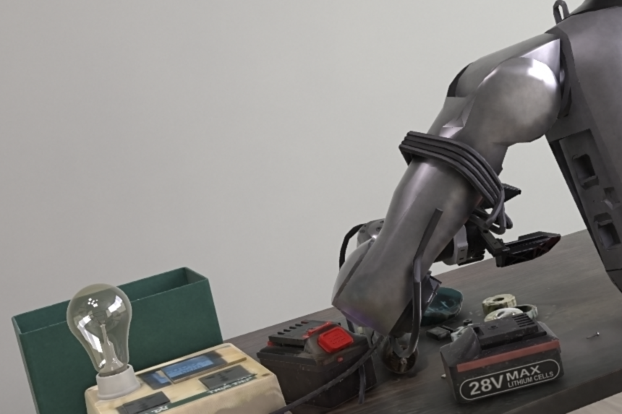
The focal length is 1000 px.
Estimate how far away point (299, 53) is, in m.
2.450
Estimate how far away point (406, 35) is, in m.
2.563
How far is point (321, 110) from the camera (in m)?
2.479
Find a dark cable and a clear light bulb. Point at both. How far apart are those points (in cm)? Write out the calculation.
Dark cable: pixel (347, 373), depth ~ 97.3 cm
Clear light bulb: pixel (106, 349), depth ~ 95.6 cm
Offset in the image plane ~ 23.1 cm
Depth offset = 97.3 - 95.6 = 1.7 cm
Straight-line distance = sqrt(offset in the image plane**2 + depth offset**2) = sqrt(23.1**2 + 1.7**2) = 23.2 cm
